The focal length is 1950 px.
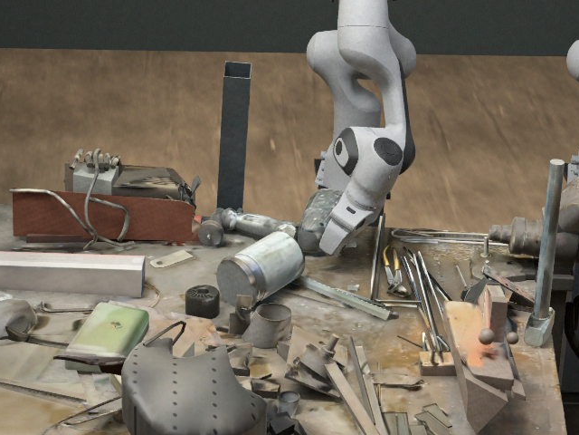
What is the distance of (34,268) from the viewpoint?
4.02 meters

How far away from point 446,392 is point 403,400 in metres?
0.09

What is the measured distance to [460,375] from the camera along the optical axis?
3.67 m

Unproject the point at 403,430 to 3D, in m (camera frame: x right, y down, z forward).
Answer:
(0.212, 0.394, 3.598)

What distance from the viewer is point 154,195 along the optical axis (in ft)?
13.91

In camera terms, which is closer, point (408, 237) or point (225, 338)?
point (225, 338)

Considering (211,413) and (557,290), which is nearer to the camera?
(211,413)

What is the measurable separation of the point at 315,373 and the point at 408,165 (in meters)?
0.67

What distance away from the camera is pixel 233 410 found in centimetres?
344.3

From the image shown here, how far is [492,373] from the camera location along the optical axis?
3.58m

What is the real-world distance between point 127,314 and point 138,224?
418 mm

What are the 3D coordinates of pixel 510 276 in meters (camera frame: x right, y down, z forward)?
(0.474, 0.127, 4.171)

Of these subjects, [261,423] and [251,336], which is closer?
[261,423]

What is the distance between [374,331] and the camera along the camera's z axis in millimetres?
3952

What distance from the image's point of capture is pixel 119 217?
4240 millimetres

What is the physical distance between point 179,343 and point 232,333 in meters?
0.12

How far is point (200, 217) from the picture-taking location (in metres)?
4.36
